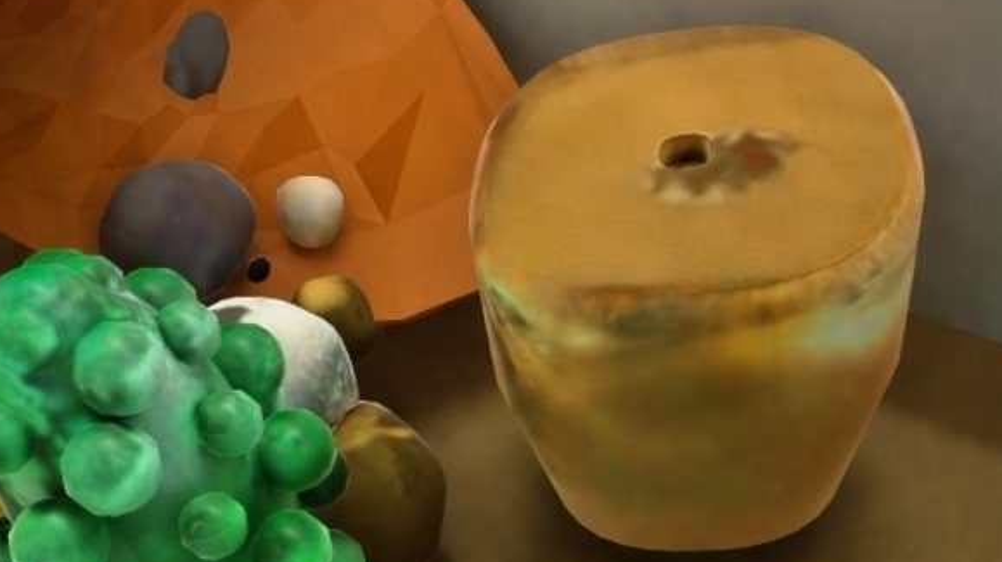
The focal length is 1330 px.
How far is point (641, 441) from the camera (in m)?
0.16
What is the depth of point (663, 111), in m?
0.17
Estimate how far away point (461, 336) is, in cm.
24.4
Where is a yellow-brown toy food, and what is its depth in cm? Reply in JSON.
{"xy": [745, 204], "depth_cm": 15.8}
